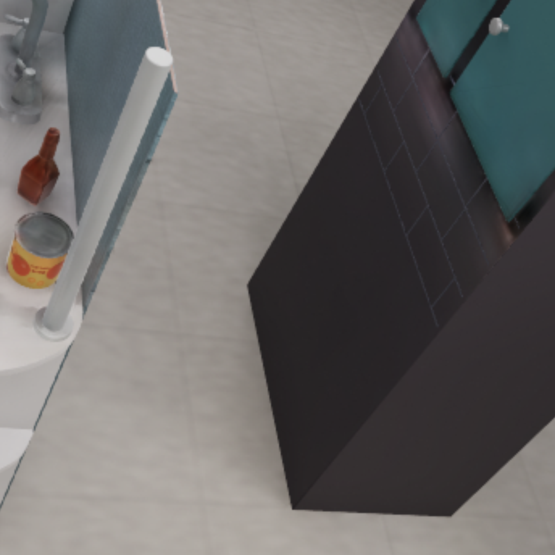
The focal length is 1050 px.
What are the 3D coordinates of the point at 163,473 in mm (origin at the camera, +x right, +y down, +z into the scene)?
(-173, 297, 1612)

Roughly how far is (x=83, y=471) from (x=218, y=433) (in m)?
0.242

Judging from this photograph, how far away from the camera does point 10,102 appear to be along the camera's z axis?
125.2cm

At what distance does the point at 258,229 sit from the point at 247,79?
18.24 inches

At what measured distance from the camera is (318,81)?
8.000 feet

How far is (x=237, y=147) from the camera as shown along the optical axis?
2171mm

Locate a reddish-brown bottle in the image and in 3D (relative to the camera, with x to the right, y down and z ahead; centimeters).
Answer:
[39,183], at (-26.6, -10.5, 115.1)

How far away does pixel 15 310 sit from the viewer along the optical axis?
1.080 metres

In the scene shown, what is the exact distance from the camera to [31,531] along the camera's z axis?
146.9 cm

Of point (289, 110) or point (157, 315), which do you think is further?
point (289, 110)

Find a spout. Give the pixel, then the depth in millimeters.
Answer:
[29,49], 1255 millimeters

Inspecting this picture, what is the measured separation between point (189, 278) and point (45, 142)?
2.563ft

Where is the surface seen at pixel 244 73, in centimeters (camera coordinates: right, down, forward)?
(-7.4, -46.2, 234.7)

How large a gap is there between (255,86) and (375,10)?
1.929 ft

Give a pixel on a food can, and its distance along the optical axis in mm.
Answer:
(39, 257), 1066 mm

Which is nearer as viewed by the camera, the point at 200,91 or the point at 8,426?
the point at 8,426

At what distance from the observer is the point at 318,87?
7.944 ft

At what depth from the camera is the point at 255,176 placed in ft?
7.000

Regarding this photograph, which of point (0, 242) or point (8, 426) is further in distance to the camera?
point (8, 426)

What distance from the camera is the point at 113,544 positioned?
150.8cm
